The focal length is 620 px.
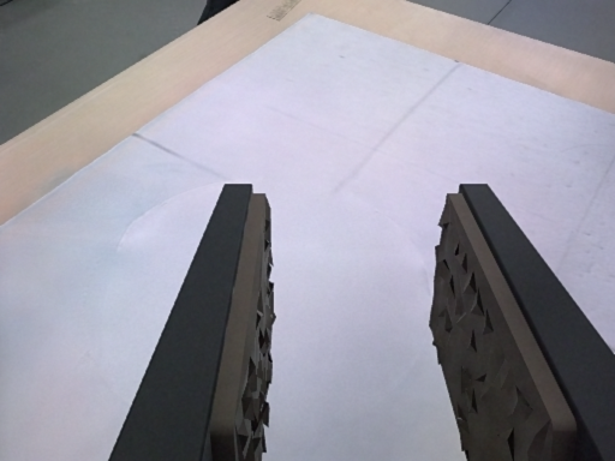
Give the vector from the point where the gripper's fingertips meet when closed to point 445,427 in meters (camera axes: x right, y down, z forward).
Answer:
(0.050, 0.077, 0.162)

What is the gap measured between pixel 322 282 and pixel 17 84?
60.30 inches

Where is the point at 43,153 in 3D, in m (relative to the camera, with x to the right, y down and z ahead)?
(-0.174, -0.051, 0.410)

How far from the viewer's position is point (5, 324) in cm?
29.0

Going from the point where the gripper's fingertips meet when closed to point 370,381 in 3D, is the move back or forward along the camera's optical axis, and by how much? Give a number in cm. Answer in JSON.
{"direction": "forward", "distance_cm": 17.6}

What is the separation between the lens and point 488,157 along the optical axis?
0.380m

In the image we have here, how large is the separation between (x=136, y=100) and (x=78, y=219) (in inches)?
5.72

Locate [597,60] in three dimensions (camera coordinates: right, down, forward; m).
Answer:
(0.233, -0.136, 0.500)

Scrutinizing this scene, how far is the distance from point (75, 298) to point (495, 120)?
27.8cm

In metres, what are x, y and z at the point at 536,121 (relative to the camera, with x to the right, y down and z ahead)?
(0.149, -0.071, 0.406)

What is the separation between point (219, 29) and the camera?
1.729 feet

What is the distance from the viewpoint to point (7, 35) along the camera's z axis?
5.754 feet

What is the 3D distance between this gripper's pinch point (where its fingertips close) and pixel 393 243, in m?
0.237

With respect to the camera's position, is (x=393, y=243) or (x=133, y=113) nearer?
(x=393, y=243)

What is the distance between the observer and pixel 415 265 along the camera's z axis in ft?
1.045

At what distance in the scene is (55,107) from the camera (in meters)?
1.522

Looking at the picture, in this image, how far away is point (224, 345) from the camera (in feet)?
0.194

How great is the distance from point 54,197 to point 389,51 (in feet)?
0.856

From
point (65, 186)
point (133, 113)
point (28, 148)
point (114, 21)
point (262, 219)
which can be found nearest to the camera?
point (262, 219)

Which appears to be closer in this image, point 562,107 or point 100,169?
point 100,169

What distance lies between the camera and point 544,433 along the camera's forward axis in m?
0.052

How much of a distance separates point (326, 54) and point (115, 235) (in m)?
0.219

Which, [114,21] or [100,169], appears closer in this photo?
[100,169]

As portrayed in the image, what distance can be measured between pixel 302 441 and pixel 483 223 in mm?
195

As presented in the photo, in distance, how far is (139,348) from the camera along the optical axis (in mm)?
282

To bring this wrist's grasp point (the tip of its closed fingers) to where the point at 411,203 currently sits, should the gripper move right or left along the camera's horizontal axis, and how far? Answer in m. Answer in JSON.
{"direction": "right", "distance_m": 0.052}

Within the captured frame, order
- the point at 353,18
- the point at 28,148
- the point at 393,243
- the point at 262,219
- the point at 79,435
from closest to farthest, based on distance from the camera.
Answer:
the point at 262,219 → the point at 79,435 → the point at 393,243 → the point at 28,148 → the point at 353,18
